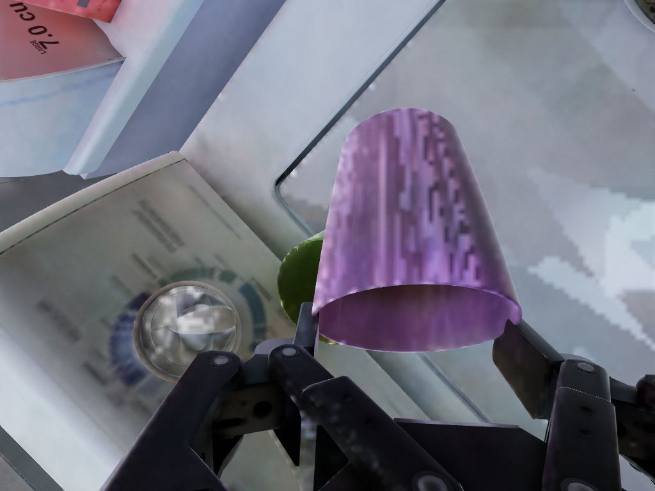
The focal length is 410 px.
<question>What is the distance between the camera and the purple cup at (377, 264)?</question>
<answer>Depth: 5 inches.</answer>
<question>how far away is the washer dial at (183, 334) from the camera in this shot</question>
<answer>10 inches from the camera.</answer>
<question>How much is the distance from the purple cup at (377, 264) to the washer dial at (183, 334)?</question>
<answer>About 7 inches apart.</answer>
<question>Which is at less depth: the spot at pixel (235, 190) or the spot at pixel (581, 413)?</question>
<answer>That's the spot at pixel (581, 413).</answer>
